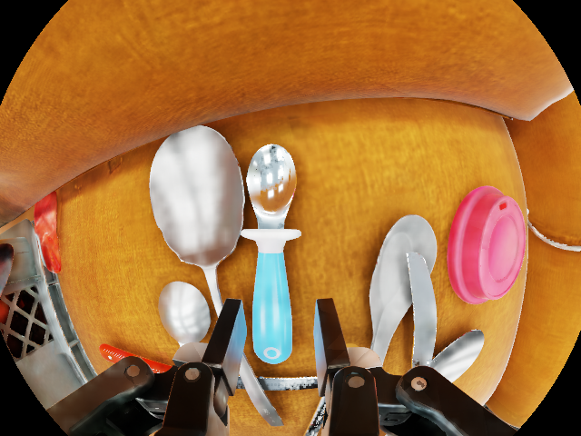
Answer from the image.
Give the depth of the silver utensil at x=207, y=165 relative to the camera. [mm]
The depth is 120 mm.
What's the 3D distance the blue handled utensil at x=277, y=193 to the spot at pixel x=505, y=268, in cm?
Approximately 18.3 cm.
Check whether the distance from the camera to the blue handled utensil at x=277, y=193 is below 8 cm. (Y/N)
N
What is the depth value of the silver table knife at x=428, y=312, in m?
0.108 m.
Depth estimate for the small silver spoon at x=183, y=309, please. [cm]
It's roughly 11.5 cm from the lens.
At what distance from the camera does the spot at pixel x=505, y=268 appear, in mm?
I'd say 103 mm.
